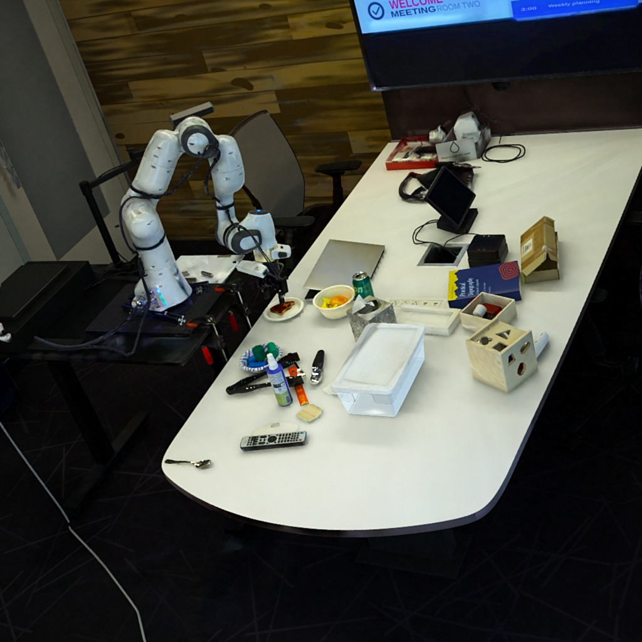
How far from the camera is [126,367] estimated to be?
492.0cm

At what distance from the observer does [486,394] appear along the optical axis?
9.259ft

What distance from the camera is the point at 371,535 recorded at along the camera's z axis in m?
2.503

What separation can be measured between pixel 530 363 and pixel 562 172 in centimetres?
130.9

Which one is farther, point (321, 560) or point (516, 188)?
point (516, 188)

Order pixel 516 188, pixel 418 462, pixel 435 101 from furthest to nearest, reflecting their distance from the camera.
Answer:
pixel 435 101, pixel 516 188, pixel 418 462

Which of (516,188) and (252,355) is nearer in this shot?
(252,355)

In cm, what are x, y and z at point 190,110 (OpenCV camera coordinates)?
(-48.1, -77.8, 354.1)

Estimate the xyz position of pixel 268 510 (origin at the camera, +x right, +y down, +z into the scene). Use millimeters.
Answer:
(-146, 524, 2647)

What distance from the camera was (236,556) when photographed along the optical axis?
359.7 centimetres

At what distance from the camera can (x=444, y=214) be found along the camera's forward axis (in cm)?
356.8

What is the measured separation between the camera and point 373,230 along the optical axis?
3852mm

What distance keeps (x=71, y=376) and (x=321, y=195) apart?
1968mm

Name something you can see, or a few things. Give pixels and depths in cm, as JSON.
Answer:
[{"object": "black tablet", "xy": [444, 194], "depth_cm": 363.3}, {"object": "plastic container", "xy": [394, 342], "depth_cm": 295.4}, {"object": "cardboard box", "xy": [535, 261], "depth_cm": 319.8}, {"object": "wooden shape sorter cube", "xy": [492, 361], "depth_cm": 277.5}]

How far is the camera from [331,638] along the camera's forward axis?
10.405 feet

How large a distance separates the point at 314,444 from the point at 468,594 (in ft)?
2.691

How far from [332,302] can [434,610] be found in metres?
1.098

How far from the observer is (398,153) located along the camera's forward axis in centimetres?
436.0
